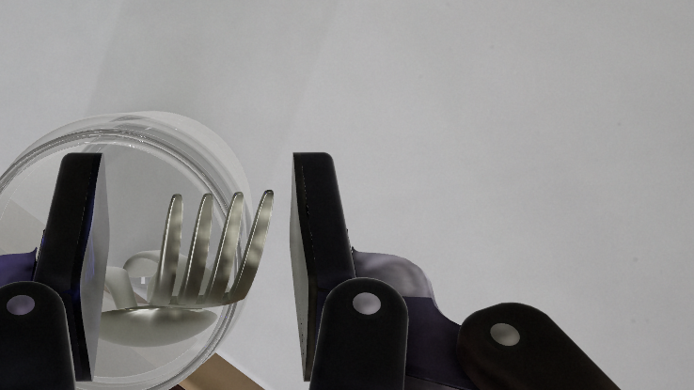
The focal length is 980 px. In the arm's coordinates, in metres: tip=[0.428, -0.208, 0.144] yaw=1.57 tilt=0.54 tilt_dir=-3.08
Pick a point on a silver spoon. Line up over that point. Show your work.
Silver spoon: pixel (162, 325)
Where the gripper would land: (212, 164)
Gap right in the picture ≈ -0.010 m
Gap up in the picture ≈ -0.034 m
Picture right, in the arm's axes = (cos(yaw), sin(yaw)) = (cos(1.57), sin(1.57)) = (0.001, 1.000)
Picture up, in the arm's axes = (-sin(yaw), cos(yaw)) = (-1.000, 0.001)
Move = gap right · picture right + gap up · picture up = -0.010 · (0.001, 1.000) + (-0.034) · (-1.000, 0.001) = (0.034, -0.010) m
Goal = tip + move = (0.428, -0.208) + (0.034, -0.010) = (0.462, -0.218) m
Distance to move = √(0.034² + (-0.010)²) = 0.035 m
Lined up to begin with (within 0.02 m)? 0.035 ≥ 0.02, so no
